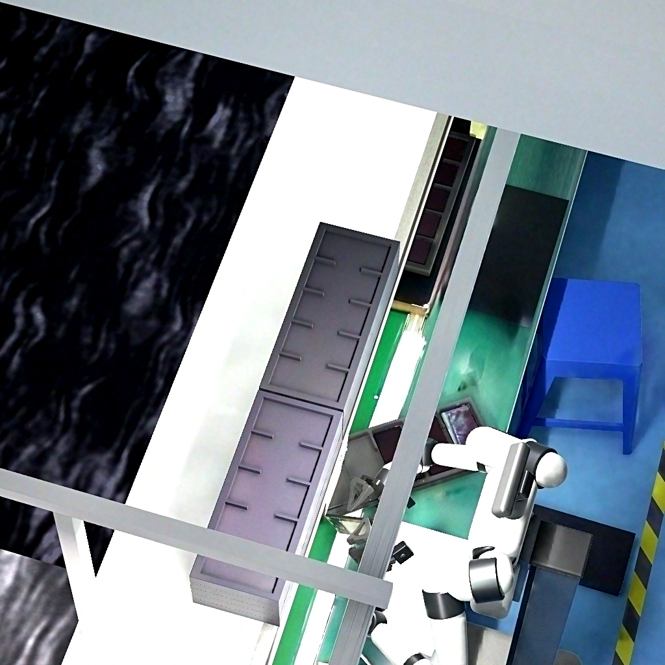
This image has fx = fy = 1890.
From the lens, pixel (530, 276) is about 5.20 m away.
Along the optical axis, the white rail at (415, 324) is offset behind pixel (565, 533) by 0.88 m.
Pixel (408, 222) is at a depth of 4.75 m.
distance from the white rail at (415, 324) to pixel (408, 222) is roughly 0.44 m
The estimated depth of pixel (366, 146) from the camera is 4.88 m.
The 3D distance between pixel (530, 276) and pixel (366, 146) comes to 0.65 m.
Measured from the camera, pixel (532, 157) is 5.43 m away.
